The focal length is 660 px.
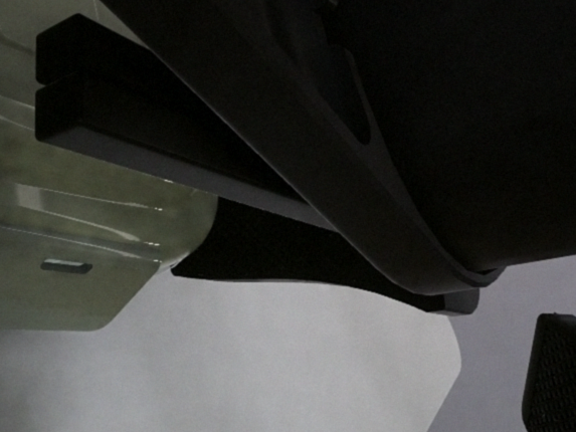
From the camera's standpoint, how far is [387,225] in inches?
2.49

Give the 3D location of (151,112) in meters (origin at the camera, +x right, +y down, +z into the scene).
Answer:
(-0.013, -0.010, 0.062)

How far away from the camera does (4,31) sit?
118 mm

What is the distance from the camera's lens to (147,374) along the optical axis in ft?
0.646

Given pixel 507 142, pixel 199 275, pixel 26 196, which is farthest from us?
pixel 199 275

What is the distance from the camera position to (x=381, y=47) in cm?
5.8

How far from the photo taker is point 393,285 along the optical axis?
0.136 meters

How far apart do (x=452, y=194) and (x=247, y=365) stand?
0.620ft

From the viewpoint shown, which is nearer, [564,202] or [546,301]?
[564,202]

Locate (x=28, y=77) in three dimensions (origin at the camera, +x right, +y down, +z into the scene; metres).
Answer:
(-0.047, -0.025, 0.119)

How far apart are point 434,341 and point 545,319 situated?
0.307 m

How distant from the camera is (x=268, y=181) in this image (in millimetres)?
77

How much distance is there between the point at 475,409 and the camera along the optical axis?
0.646 m

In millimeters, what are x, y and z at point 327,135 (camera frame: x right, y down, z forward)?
(3, -6, 52)

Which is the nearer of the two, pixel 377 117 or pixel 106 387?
pixel 377 117

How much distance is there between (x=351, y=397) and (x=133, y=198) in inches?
7.64

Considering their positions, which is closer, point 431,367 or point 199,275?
point 199,275

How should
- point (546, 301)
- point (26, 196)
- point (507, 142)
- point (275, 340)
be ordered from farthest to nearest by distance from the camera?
point (546, 301), point (275, 340), point (26, 196), point (507, 142)

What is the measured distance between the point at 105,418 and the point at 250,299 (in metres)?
0.092

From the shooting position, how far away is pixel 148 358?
20.0 centimetres

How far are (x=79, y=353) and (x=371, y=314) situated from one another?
197 mm

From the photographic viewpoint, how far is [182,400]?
8.07 inches

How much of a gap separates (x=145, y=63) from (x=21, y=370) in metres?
0.124
